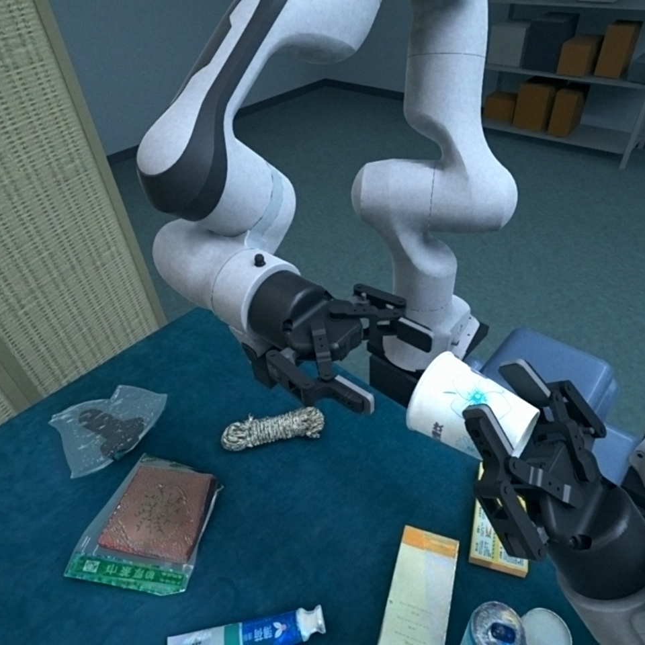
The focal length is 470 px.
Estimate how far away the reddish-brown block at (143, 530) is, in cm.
68.7
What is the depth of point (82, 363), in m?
1.438
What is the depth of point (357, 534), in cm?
70.5
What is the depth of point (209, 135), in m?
0.423
